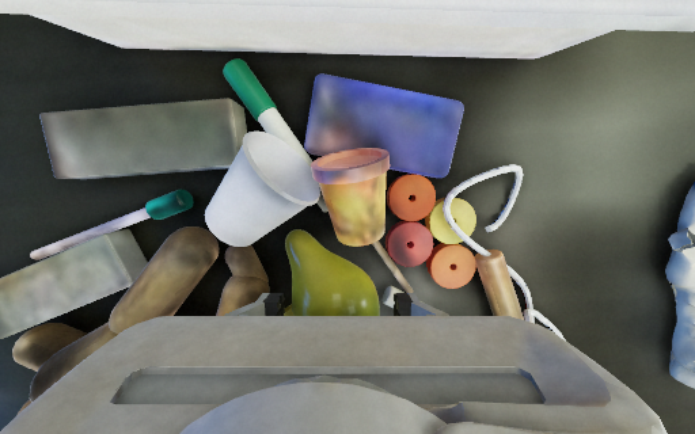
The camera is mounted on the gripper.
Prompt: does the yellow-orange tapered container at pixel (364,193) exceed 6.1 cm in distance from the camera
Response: yes

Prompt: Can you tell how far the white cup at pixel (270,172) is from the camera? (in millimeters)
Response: 181 mm

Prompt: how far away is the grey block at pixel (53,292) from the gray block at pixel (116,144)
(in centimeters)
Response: 12.3 cm

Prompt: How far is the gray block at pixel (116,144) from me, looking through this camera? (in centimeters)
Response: 17.0 cm

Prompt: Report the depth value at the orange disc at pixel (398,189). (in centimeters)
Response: 18.7 cm

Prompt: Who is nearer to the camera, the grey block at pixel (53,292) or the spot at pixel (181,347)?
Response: the spot at pixel (181,347)

